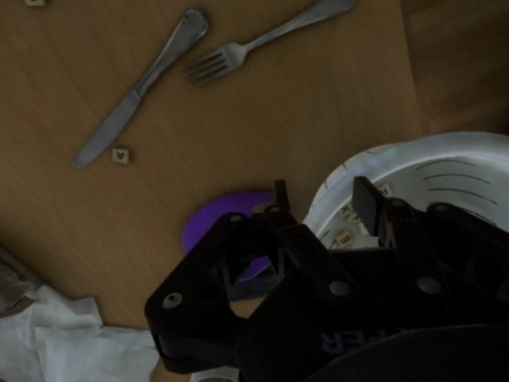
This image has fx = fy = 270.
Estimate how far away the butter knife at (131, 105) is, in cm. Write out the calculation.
Real size ~ 24.5 cm
Edges: (84, 166), (203, 13)
Size in the image = sqrt((203 - 84)**2 + (166 - 13)**2) = 194 px
Distance from the camera = focal length * real size / size in the image = 270 * 24.5 / 194 = 34.1 cm
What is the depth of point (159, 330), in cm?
7.5
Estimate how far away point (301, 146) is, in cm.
35.4
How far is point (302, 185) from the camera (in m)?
0.38
